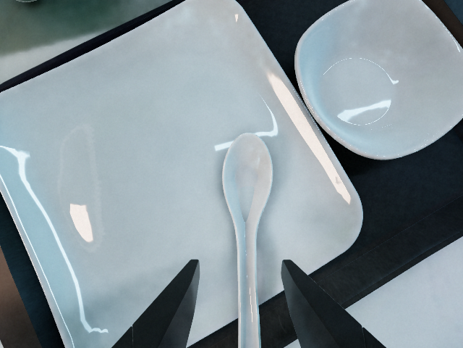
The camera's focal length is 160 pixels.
What two moves in the plane perpendicular to the gripper's axis would put the TCP in line with the white dish at column 379, row 51 (inches)? Round it.
Right 5 inches, up 5 inches.
Quick one: in the hand's frame, is the point at column 173, row 106 up or down from the tool line, and how far (inches)? Round it.
Up 3 inches.
State the gripper-frame displacement from the fingertips to the point at column 5, row 295. I need it in inches. Round it.
Left 6 inches, down 2 inches, forward 1 inch.
What's the spacing between the jaw tips and the white spoon at column 256, row 161 (inches)? Round it.
3 inches.
Move the jaws to point at the point at column 85, row 25: how far each way (inches)? Round it.
Left 6 inches, up 7 inches.
